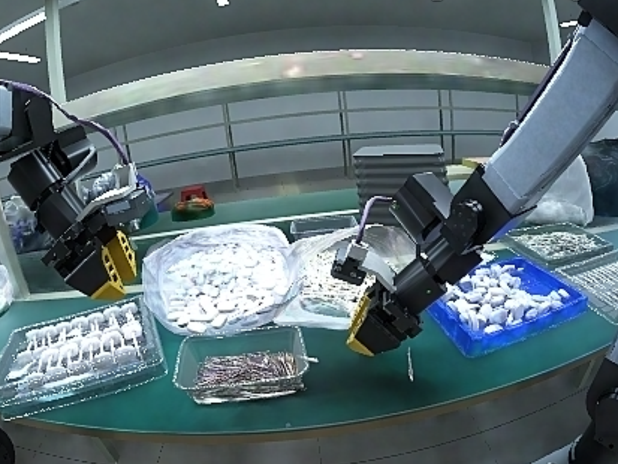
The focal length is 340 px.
> Find the depth of the clear tray at (148, 345).
431 mm.
> Q: distance between point (338, 303) and point (602, 319)?
507 mm.
> Work out how far point (322, 403) is from the camera's viewpoint.
384 mm.
> Find the distance between point (602, 319) and the camera.
439 mm.
> Judging from the image, how far is point (567, 294) from the clear tray at (148, 345)?
727 mm.
> Please report how much more distance separates the camera from point (264, 445) than from point (567, 294).
569 mm.
> Tell me how far into the scene point (415, 180) sits, measured from the camera.
380 mm.
> What is the true 3D distance from point (264, 445) to point (473, 382)?
982 mm.
